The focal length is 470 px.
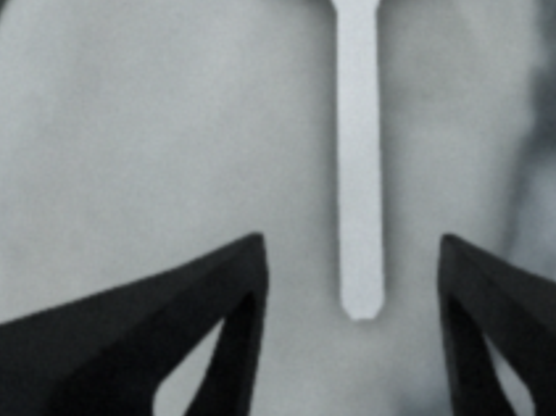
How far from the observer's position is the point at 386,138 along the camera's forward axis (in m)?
0.16

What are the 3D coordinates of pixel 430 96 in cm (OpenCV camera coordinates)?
(5.2, -3.9, 15.4)

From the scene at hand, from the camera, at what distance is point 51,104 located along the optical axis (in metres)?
0.18

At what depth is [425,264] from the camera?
152mm

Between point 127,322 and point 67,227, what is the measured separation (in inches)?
5.63

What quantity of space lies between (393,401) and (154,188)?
114 mm

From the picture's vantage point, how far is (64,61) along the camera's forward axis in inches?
7.24

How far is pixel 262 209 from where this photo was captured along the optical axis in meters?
0.16

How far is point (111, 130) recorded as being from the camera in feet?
0.58

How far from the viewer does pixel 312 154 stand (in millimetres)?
161

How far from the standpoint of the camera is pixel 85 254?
176mm

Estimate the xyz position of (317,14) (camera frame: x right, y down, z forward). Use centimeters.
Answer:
(1.3, -7.1, 16.4)

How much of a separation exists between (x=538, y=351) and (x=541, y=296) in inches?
0.44

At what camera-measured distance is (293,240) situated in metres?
0.16

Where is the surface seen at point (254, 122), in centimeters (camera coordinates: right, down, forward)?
(-0.9, -3.0, 16.6)

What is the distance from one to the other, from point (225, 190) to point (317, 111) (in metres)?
0.04
